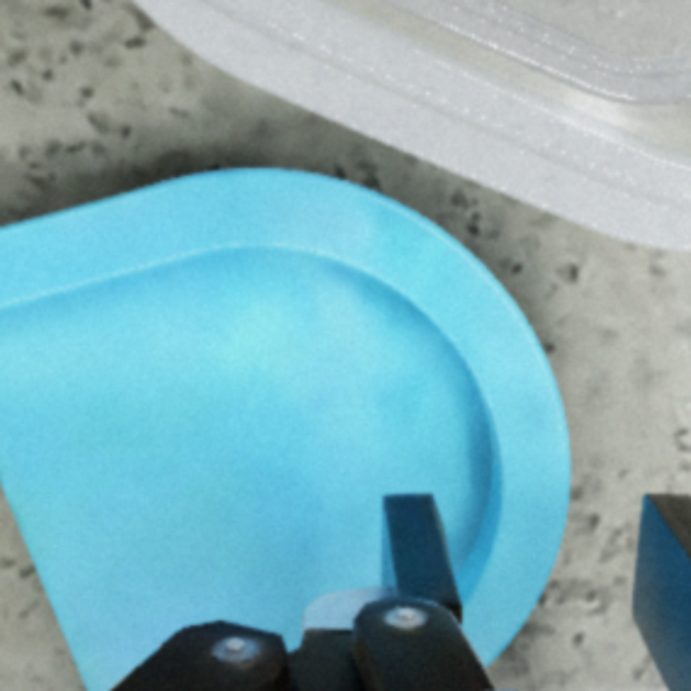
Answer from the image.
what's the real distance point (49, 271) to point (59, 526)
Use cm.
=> 5.1 centimetres
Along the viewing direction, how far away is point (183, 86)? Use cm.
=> 19.0 centimetres
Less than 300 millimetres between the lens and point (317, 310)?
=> Yep
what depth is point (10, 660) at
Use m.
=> 0.216 metres
